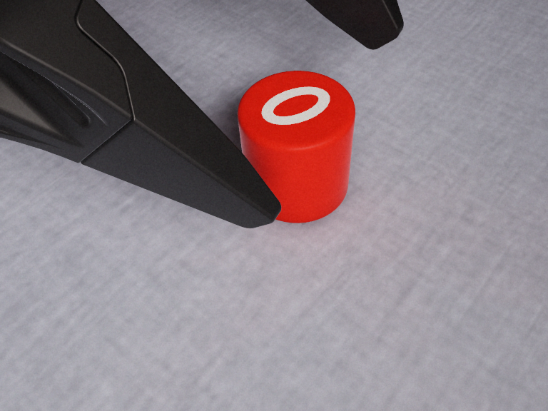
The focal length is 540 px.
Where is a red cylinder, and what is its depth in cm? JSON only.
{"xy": [305, 158], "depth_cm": 12.3}
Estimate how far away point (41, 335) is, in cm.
12.7
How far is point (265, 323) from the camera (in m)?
0.127
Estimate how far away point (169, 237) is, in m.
0.143
